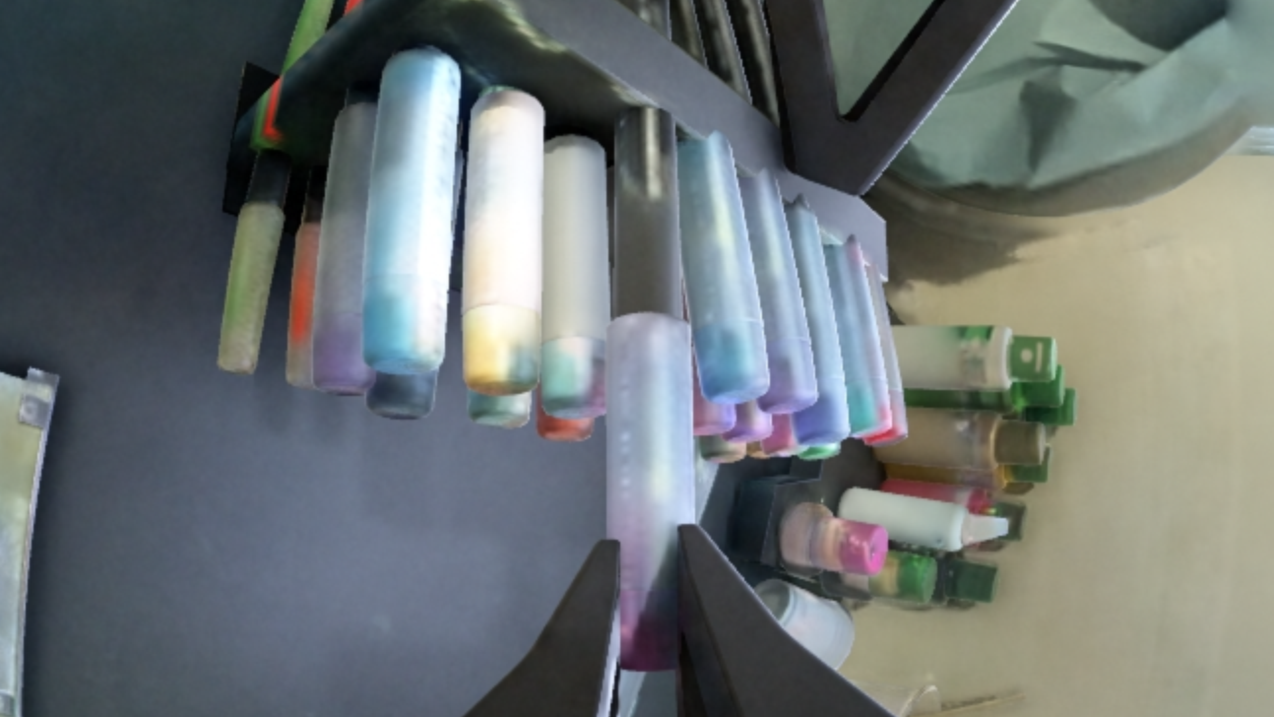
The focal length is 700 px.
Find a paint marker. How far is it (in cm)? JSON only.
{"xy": [637, 400], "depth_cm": 9.8}
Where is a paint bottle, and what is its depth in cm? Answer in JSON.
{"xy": [965, 450], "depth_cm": 36.8}
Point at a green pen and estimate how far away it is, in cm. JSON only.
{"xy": [243, 349], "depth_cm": 13.8}
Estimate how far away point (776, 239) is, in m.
0.133
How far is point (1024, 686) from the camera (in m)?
0.346
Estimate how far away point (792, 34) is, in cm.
12.3
